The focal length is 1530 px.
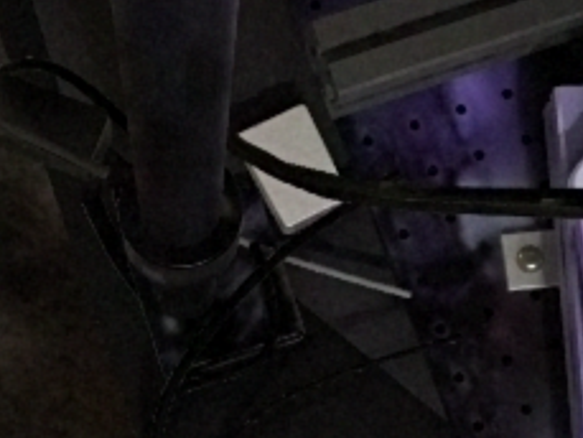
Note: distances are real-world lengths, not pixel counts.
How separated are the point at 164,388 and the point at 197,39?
375 mm

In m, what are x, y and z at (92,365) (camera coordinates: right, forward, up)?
(-0.192, 1.470, -0.141)

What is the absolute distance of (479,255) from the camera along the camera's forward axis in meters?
0.751

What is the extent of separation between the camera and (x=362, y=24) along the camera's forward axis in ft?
2.369

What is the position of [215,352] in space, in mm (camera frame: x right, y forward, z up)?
(-37, 732, -64)

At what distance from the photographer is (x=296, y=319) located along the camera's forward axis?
739 millimetres

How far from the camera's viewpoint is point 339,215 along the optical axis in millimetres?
746

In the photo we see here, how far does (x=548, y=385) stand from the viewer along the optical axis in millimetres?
738

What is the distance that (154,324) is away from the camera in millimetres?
734

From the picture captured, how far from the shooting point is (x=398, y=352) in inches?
28.42

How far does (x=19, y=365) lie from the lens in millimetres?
1465

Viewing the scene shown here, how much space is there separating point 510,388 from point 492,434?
2.4 cm

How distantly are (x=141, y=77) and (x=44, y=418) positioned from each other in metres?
1.106

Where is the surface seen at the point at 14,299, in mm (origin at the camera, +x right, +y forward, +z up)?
(-270, 1480, -78)

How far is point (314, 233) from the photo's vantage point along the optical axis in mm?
741
